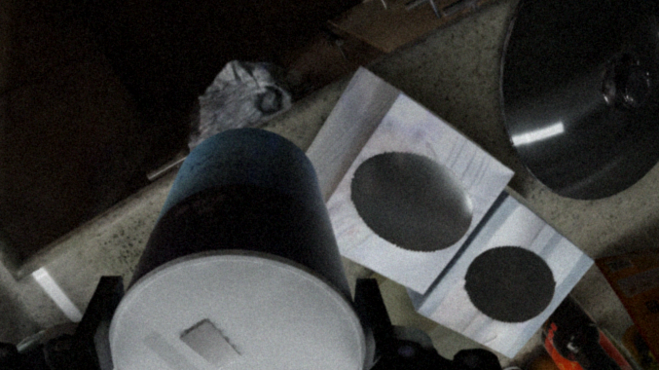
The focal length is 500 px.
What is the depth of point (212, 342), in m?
0.15
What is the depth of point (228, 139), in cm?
24.7
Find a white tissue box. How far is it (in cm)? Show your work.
Position in the image: (390, 213)
Edge pixels: (345, 256), (439, 116)
Size in pixels = sqrt((439 - 345)^2 + (256 - 116)^2) = 169 px
True size ≈ 11.2 cm
Distance = focal length * true size / size in pixels = 500 * 11.2 / 169 = 33.1 cm
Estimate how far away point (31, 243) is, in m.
0.56
